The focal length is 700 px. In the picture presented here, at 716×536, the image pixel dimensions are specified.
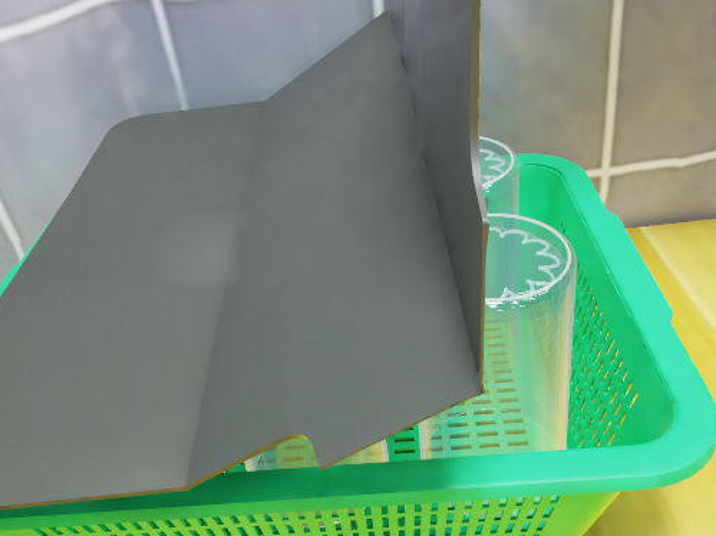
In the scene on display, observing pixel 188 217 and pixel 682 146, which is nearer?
pixel 188 217

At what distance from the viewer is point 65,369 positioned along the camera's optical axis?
0.26 meters

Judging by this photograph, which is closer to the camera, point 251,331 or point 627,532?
point 251,331

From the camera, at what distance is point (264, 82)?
47.6cm

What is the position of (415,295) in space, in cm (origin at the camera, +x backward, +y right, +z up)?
(-21.0, 1.7, -0.8)

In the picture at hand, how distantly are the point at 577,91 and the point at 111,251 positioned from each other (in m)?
0.33

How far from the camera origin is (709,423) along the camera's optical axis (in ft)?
0.86

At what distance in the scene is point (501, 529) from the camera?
1.024ft

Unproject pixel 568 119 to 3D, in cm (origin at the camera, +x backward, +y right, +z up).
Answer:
(-49.8, 15.1, 10.6)

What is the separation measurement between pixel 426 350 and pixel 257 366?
0.227ft

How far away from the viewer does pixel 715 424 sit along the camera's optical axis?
0.26 metres

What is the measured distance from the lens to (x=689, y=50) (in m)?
0.47

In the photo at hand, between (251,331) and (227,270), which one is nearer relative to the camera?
(251,331)

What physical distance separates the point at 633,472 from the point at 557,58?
1.027 ft

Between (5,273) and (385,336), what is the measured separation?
355 millimetres

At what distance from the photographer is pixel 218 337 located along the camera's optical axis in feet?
0.87

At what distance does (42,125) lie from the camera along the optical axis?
45.7 centimetres
